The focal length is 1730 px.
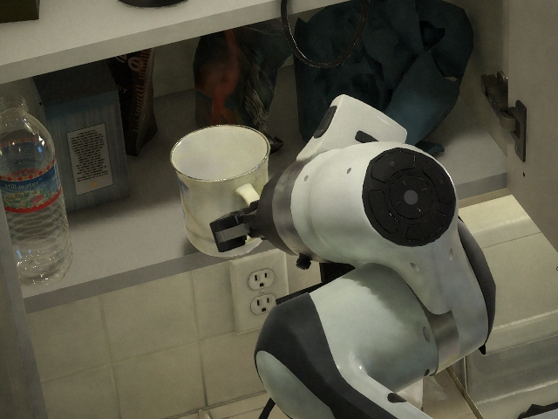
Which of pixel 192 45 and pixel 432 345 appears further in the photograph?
pixel 192 45

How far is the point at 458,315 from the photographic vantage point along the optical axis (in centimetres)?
124.3

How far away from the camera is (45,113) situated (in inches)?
64.04

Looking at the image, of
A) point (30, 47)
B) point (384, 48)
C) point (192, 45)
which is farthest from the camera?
point (192, 45)

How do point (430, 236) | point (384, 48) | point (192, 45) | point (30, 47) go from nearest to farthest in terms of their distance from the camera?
point (430, 236), point (30, 47), point (384, 48), point (192, 45)

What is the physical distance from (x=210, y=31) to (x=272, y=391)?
42.5 cm

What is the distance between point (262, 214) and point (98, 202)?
365 millimetres

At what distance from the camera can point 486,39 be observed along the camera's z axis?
1.721m

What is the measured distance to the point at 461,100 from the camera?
1828 millimetres

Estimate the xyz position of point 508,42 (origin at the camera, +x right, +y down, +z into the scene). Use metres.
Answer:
(0.221, -0.161, 1.662)

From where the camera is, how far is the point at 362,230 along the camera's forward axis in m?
1.206

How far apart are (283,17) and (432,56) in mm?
244

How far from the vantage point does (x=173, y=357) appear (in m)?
2.099

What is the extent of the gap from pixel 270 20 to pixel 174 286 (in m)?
0.468

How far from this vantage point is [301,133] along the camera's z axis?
5.815 ft

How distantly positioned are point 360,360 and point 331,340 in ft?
0.082

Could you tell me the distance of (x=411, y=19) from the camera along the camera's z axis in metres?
1.696

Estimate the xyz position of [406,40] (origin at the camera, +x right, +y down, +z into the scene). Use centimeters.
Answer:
(12.6, -16.7, 170.8)

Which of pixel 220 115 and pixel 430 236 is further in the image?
pixel 220 115

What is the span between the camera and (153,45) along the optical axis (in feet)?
5.044

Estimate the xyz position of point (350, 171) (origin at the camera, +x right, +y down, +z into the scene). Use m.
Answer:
(0.051, -0.027, 1.218)

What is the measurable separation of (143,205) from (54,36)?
0.248 metres

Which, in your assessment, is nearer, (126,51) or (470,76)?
(126,51)
